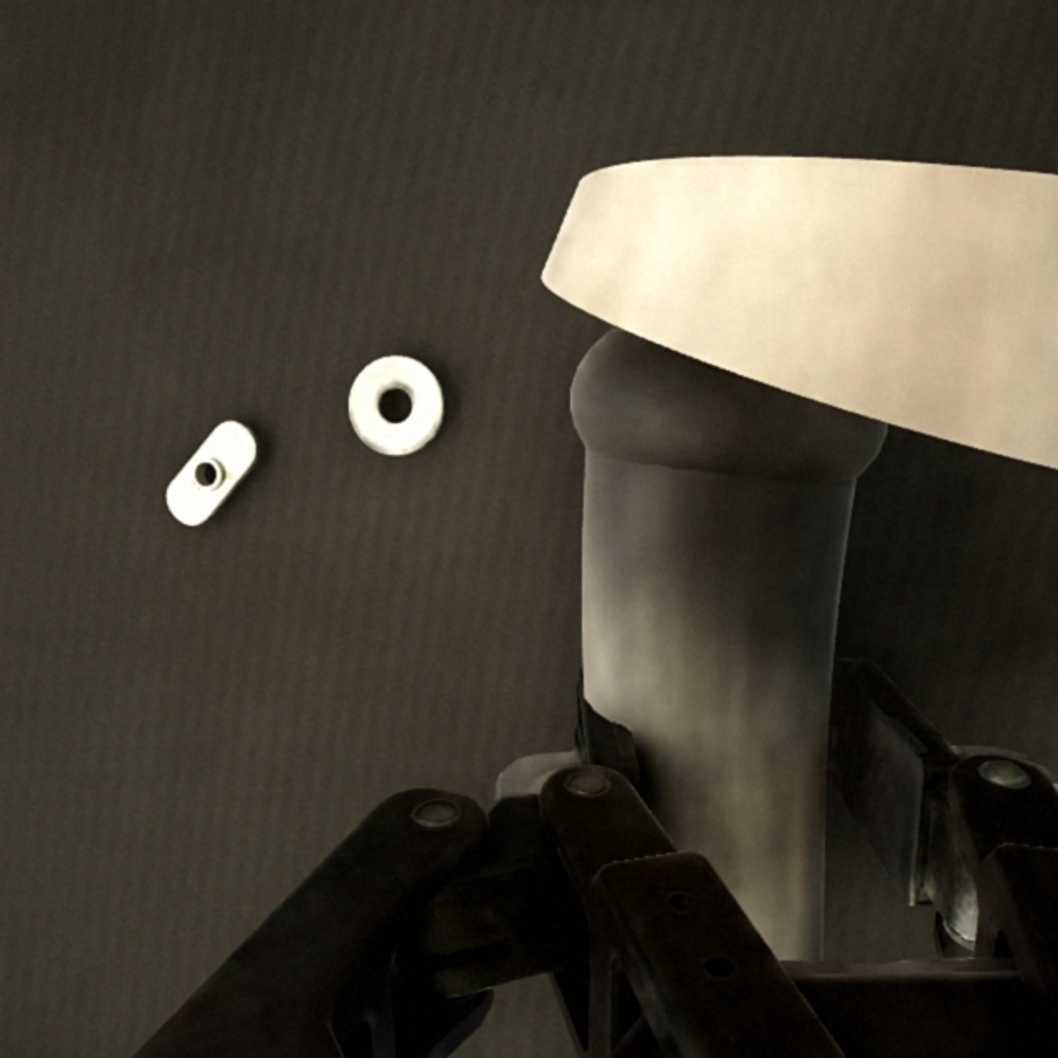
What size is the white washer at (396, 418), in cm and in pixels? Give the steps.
Actual size: about 1.9 cm
Endpoints: (396, 355), (396, 455)
Apparent size = 455 - 355 = 100 px
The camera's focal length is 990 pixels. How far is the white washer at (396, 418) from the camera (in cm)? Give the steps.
Distance = focal length * actual size / apparent size = 990 * 1.9 / 100 = 18.8 cm
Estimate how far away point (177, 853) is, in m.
0.210
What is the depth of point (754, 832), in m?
0.137
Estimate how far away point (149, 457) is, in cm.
20.7
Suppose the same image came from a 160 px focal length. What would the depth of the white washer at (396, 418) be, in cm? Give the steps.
Distance = focal length * actual size / apparent size = 160 * 1.9 / 100 = 3.0 cm
